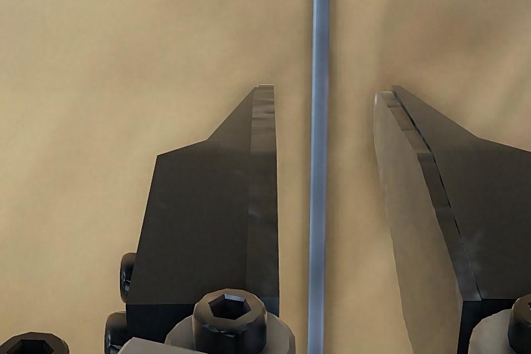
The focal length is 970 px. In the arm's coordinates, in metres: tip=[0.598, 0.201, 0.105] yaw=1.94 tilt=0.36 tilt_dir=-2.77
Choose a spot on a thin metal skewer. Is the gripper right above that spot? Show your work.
Thin metal skewer: at (322, 48)
Spot straight below the gripper: (320, 99)
Offset right in the image ≈ 0.001 m
Offset up in the image ≈ 0.007 m
Image right, in the arm's axes = (cos(yaw), sin(yaw)) = (cos(1.94), sin(1.94)) = (-0.361, 0.933)
Image up, in the arm's axes = (-sin(yaw), cos(yaw)) = (-0.933, -0.361)
Move = offset right · image right + offset up · image up = 0.001 · (-0.361, 0.933) + 0.007 · (-0.933, -0.361) = (-0.007, -0.002) m
Goal = tip + move = (0.598, 0.201) + (-0.007, -0.002) = (0.591, 0.199) m
Length of the move = √((-0.007)² + (-0.002)²) = 0.007 m
Lined up (within 0.02 m)? 0.007 < 0.02, so yes
